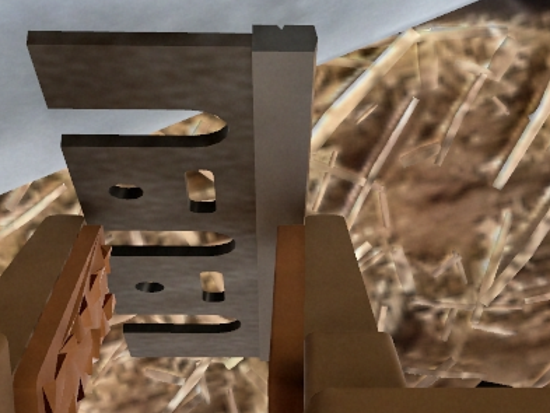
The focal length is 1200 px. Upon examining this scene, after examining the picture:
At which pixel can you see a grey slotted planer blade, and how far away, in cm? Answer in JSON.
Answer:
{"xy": [276, 95], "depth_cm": 10.8}

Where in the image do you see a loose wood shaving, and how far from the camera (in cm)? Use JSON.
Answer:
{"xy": [503, 179], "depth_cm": 29.8}

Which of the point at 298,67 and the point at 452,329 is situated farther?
the point at 452,329

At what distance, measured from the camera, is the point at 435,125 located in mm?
302

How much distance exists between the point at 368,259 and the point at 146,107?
0.210m

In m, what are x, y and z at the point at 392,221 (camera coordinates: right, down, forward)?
(0.031, 0.004, 0.313)

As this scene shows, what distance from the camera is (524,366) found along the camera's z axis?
1.039 ft

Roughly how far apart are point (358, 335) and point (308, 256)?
1.01 inches

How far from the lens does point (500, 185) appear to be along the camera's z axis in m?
0.299

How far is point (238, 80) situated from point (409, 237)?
212mm

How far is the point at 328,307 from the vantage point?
4.32 inches

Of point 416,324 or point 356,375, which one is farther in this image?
point 416,324

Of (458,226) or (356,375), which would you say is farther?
(458,226)

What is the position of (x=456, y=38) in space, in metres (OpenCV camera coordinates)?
(0.045, -0.041, 0.293)

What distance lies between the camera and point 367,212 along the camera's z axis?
0.312 metres

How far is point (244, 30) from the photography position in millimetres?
213

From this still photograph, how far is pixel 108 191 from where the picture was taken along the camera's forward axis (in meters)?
0.128

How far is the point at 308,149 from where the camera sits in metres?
0.118

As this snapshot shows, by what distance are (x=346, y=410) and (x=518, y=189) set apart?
0.244 meters
